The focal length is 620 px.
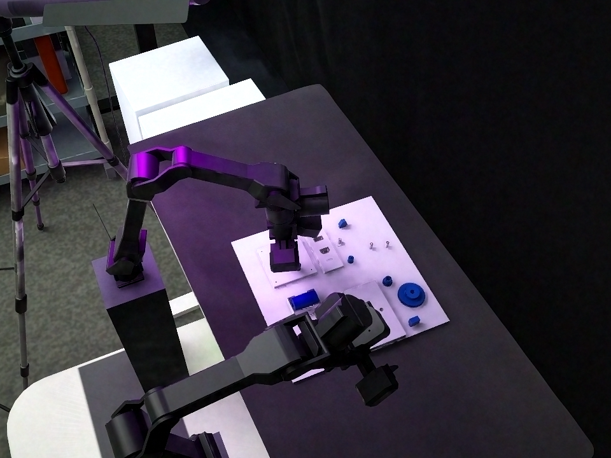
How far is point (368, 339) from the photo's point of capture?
3.127 feet

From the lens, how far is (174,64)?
2172mm

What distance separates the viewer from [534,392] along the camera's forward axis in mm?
1332

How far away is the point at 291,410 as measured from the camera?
1.281 m

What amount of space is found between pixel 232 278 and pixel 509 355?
0.642 meters

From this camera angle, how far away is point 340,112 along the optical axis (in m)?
1.782

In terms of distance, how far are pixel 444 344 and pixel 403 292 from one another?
0.146 meters

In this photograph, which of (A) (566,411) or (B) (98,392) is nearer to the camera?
(A) (566,411)

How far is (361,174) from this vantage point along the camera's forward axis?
5.427 feet

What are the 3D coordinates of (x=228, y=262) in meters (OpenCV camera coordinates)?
(-0.185, 0.080, 1.478)

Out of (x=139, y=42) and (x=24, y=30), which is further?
(x=139, y=42)

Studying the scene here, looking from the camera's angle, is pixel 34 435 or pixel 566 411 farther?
pixel 34 435

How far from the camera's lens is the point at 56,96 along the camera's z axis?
4.660 feet

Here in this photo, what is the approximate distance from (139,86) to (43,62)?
0.388m

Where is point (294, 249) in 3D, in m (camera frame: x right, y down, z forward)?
(-0.022, 0.043, 1.304)

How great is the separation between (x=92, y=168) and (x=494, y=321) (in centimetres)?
195.1

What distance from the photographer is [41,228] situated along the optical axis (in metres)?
2.489

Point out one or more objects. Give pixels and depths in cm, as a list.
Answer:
- light stand (20,97): 148.8 cm
